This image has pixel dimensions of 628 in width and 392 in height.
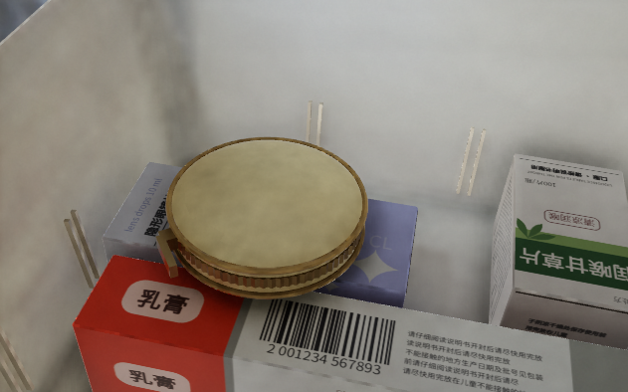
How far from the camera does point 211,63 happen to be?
24.7 centimetres

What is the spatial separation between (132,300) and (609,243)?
13.3 cm

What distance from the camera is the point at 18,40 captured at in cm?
16.9

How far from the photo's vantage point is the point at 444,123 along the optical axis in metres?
0.24

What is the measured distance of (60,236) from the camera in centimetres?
19.6

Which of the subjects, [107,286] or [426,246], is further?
[426,246]

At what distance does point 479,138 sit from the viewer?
0.790 ft

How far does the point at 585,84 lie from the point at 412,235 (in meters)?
0.08

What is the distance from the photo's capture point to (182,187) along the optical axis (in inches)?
7.23

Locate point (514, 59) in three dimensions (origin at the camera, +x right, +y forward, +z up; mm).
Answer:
(63, 221, 43)

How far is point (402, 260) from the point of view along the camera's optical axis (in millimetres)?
189

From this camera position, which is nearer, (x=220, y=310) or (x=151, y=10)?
(x=220, y=310)

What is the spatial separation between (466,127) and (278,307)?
0.10 meters

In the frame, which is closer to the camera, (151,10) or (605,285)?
(605,285)

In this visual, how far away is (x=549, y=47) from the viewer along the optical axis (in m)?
0.22

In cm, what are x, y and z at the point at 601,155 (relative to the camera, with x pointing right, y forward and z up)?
(9.7, 23.5, 1.4)

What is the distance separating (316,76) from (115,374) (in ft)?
0.39
